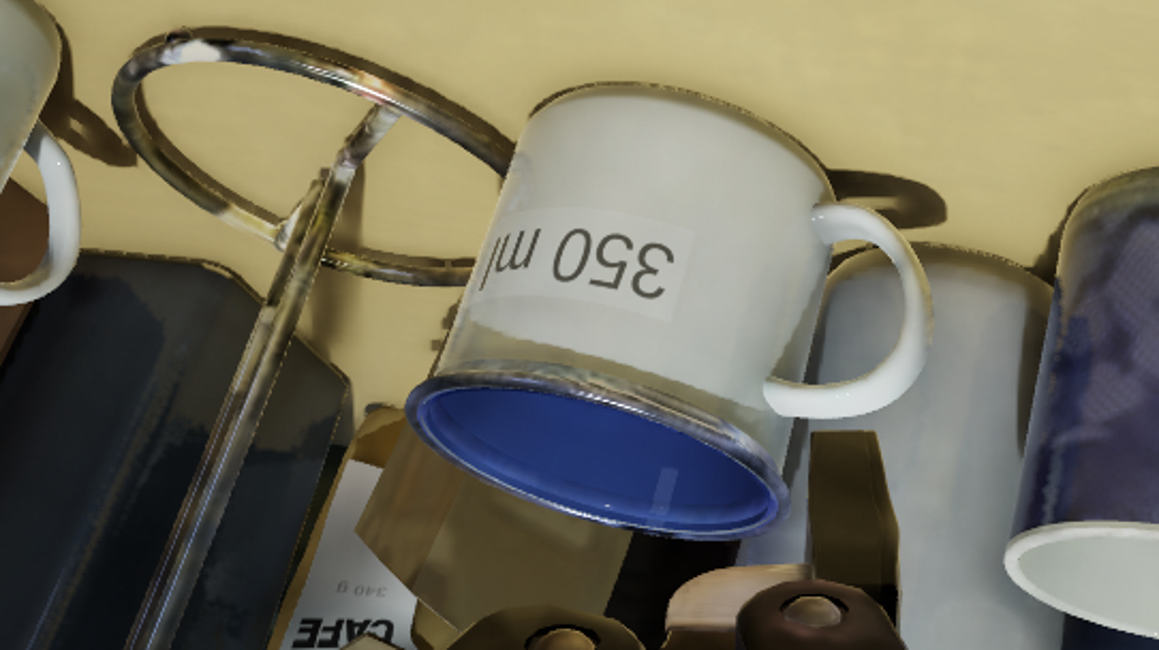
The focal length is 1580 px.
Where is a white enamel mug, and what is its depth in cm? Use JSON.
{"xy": [623, 345], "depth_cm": 36.5}
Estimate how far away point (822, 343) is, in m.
0.439
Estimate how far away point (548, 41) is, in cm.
39.7
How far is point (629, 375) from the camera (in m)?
0.362
